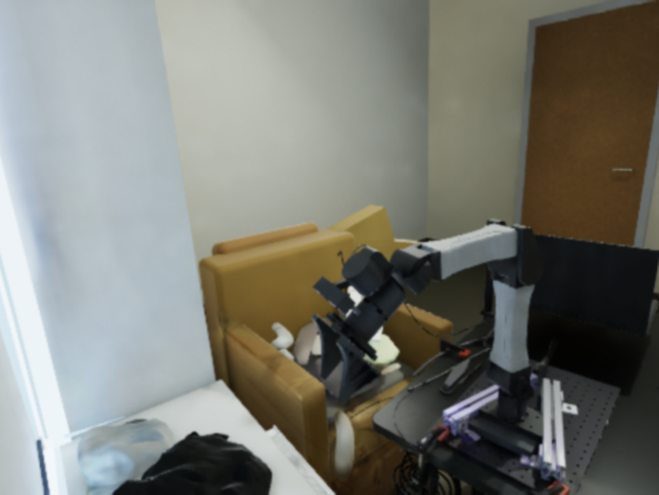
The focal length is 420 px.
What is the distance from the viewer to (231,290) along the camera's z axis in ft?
5.496

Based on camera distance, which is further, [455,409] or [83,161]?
[455,409]

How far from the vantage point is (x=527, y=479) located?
0.836 metres

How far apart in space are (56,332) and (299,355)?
0.924m

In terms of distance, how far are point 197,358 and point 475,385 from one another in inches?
30.07

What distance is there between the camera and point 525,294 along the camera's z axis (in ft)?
2.755

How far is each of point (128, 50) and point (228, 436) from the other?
886 mm

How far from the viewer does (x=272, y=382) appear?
142.2 centimetres

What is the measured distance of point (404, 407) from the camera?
1081 mm

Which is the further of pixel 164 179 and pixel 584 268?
pixel 584 268

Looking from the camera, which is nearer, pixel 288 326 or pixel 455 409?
pixel 455 409

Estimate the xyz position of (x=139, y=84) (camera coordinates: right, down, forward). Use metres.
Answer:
(-0.419, -0.358, 0.919)

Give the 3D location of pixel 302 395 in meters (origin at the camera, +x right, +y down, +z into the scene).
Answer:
(-0.082, 0.449, 1.264)

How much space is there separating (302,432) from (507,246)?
0.891 meters

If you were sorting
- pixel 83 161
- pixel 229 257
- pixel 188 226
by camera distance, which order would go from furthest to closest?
pixel 229 257, pixel 188 226, pixel 83 161

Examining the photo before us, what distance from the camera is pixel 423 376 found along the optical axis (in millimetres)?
1207

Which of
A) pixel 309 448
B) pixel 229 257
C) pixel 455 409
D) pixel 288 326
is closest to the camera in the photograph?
pixel 455 409

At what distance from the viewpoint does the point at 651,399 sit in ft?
3.459

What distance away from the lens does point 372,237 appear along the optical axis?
7.154ft

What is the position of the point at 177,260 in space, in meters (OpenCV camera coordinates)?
(-0.382, 0.033, 1.049)

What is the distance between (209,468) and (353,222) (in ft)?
4.791

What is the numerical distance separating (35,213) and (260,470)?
0.696m

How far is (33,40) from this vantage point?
0.802 metres
